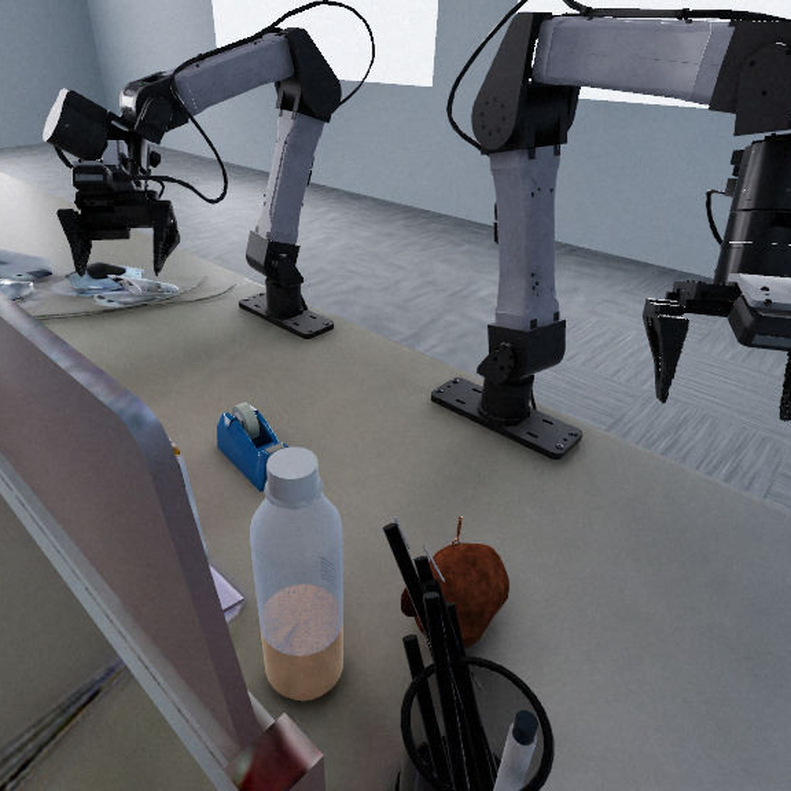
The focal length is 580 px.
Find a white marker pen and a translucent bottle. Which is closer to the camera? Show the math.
White marker pen: pixel (517, 751), depth ≈ 31.2 cm
Translucent bottle: pixel (295, 670), depth ≈ 42.8 cm
Depths: 31.2 < 42.8
Closer to the camera: white marker pen
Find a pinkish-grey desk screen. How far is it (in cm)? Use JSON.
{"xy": [128, 534], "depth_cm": 29.1}
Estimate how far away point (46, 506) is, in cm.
44.1
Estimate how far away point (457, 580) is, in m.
0.457
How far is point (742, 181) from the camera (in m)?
0.444
